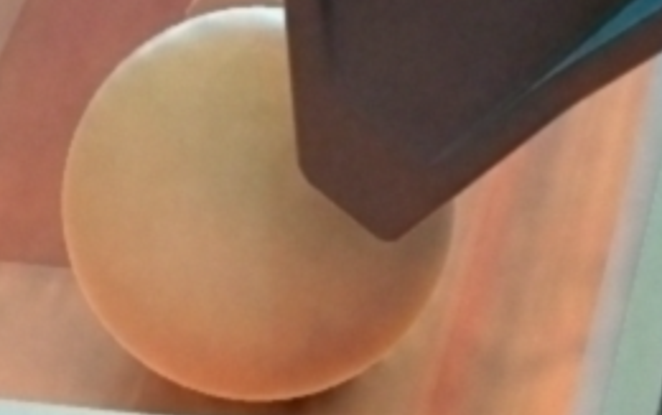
Query: Quick one: the spot at (538, 126) or the spot at (240, 1), which is farther out from the camera?
Result: The spot at (240, 1).
Query: What's the range from the camera to the spot at (597, 238)?
Result: Approx. 21.6 inches.
Query: How much is the distance from the spot at (169, 143) to the spot at (597, 238)?
Result: Approx. 2.7 inches.
Query: Looking at this photo, what's the depth of the spot at (403, 301)?
Result: Approx. 19.9 inches.
Query: How far away does the spot at (151, 202) sit from the point where this was shot?
Result: Approx. 19.6 inches.
Query: Say whether the spot at (92, 342) is located less than 50 inches from the camera that shot this.
Result: Yep.
Query: How far into the scene is the spot at (169, 143), counting from the camera?
Result: Approx. 19.6 inches.
Query: Measure the straight-line distance from the spot at (151, 202) to the spot at (240, 1).
Result: Approx. 2.7 inches.
